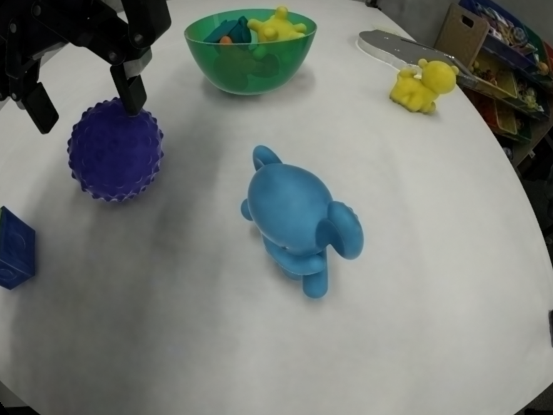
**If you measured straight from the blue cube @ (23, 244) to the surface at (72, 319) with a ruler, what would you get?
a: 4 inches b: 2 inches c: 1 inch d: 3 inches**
a

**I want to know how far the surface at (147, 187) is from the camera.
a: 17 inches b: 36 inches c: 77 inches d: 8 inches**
d

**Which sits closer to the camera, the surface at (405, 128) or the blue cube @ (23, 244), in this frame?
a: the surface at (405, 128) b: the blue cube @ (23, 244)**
b

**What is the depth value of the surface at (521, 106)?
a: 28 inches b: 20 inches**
a

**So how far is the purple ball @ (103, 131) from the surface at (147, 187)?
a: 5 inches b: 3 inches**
b

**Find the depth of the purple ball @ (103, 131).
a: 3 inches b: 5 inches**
b

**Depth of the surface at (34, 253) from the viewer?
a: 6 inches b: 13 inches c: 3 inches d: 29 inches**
a

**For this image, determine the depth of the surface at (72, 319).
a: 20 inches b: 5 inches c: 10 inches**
b

